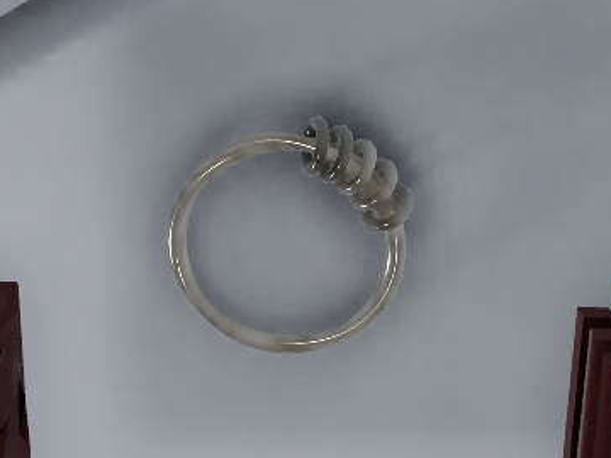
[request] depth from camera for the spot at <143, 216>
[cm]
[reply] 11.7
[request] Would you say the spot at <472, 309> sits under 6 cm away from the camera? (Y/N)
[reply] N.
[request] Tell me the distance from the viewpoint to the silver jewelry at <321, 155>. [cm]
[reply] 10.7
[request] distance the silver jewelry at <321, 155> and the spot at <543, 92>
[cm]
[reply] 2.3
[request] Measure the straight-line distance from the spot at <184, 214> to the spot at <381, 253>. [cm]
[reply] 2.0
